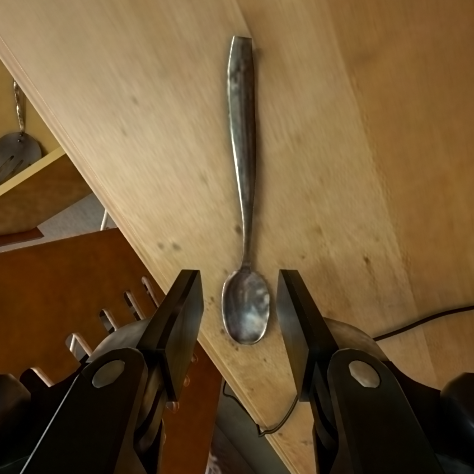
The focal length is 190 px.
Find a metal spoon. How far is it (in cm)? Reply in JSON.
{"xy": [251, 308], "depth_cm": 15.8}
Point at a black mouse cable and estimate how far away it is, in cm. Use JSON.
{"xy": [456, 311], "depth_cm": 16.1}
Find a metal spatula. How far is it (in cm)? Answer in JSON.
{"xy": [19, 143], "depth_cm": 27.0}
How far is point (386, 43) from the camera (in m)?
0.114
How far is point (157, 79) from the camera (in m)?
0.118
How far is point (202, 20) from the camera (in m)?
0.111
